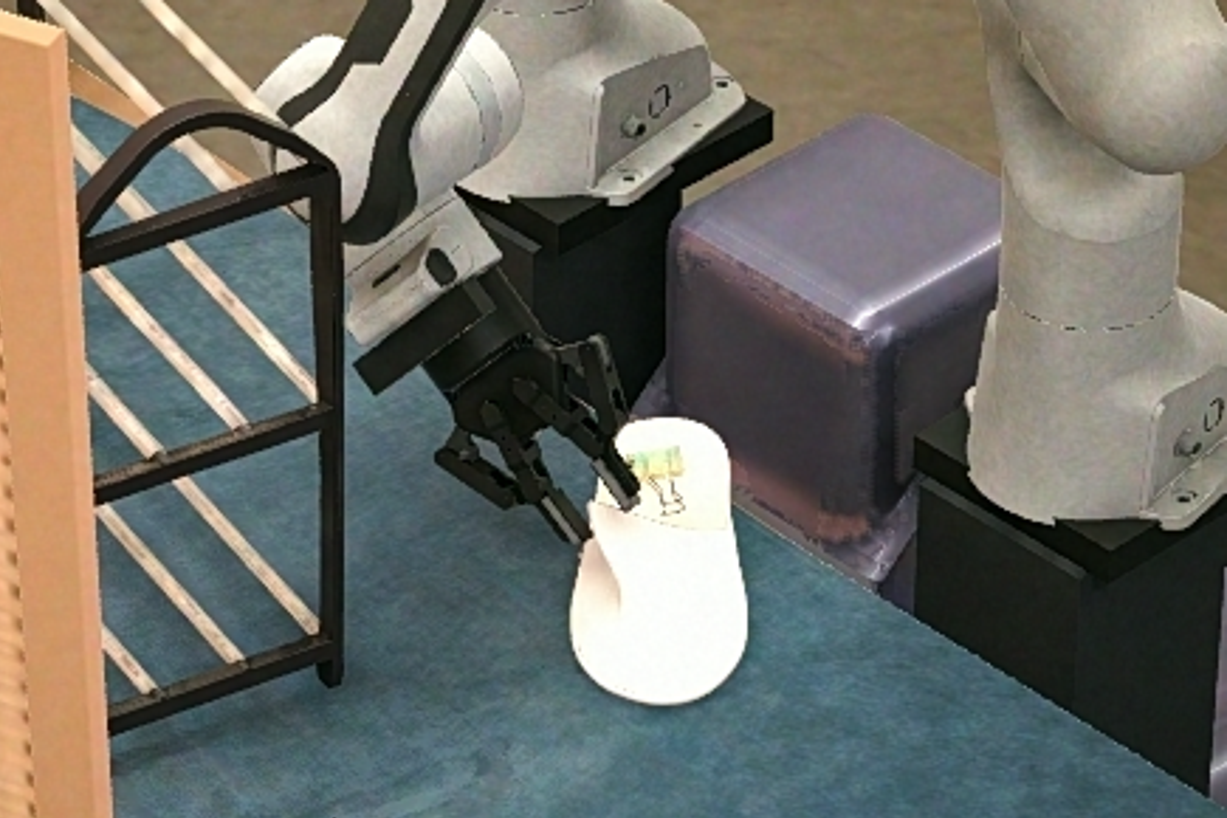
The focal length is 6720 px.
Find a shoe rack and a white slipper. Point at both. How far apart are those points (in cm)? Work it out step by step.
Shoe rack: pixel (179, 119), depth ≈ 384.6 cm
White slipper: pixel (644, 579), depth ≈ 415.7 cm
Difference across the image ≈ 38.7 cm
Depth difference = 415.7 - 384.6 = 31.1 cm
Distance = √(difference across the image² + depth difference²) = √(38.7² + 31.1²) = 49.6 cm
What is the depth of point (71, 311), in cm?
307.6
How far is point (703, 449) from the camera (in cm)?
430.6
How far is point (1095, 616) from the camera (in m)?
4.233
